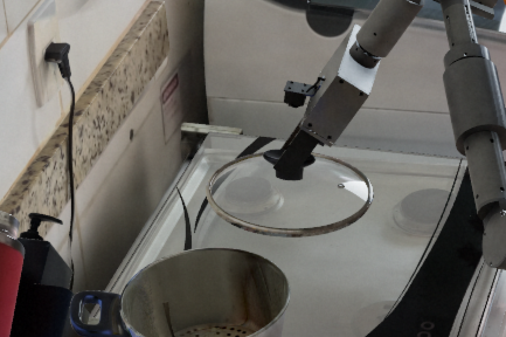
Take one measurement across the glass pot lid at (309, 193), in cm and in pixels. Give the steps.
Actual size ≈ 20.3 cm
Endpoints: (205, 193), (373, 193)
Apparent size = 373 − 205 = 168 px
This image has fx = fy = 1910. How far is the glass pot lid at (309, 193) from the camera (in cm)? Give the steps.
Depth = focal length × actual size ÷ apparent size = 1910 × 20.3 ÷ 168 = 230.8 cm
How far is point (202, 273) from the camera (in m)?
2.107
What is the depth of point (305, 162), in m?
2.286
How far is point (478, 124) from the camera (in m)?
2.004
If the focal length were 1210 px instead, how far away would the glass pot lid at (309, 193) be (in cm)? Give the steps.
Depth = focal length × actual size ÷ apparent size = 1210 × 20.3 ÷ 168 = 146.2 cm
